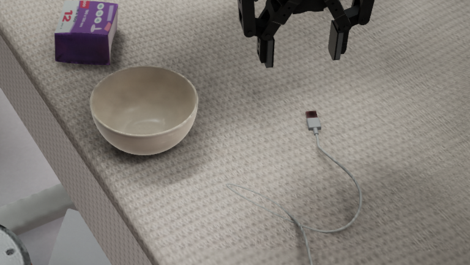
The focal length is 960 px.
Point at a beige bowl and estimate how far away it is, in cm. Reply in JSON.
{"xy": [149, 97], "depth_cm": 108.1}
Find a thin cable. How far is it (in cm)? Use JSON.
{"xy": [347, 226], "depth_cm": 96.1}
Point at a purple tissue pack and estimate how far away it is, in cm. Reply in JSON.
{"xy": [75, 30], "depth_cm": 112.7}
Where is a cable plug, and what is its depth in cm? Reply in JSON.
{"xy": [310, 122], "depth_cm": 107.7}
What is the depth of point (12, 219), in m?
1.880
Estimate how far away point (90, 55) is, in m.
1.142
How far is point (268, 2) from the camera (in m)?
0.943
